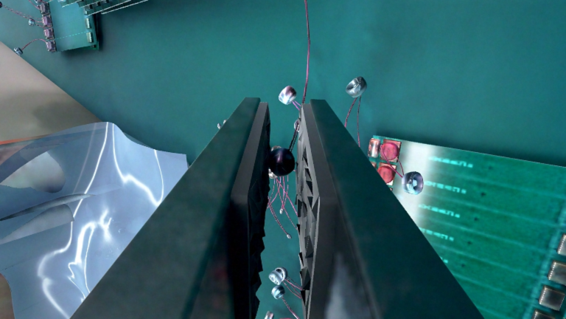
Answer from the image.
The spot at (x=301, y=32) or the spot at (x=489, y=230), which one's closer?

It looks like the spot at (x=489, y=230) is nearer.

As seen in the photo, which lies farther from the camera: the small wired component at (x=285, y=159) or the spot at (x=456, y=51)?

The spot at (x=456, y=51).

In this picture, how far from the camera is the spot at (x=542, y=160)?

Roughly 11.0 centimetres.

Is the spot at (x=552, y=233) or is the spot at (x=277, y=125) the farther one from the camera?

The spot at (x=277, y=125).

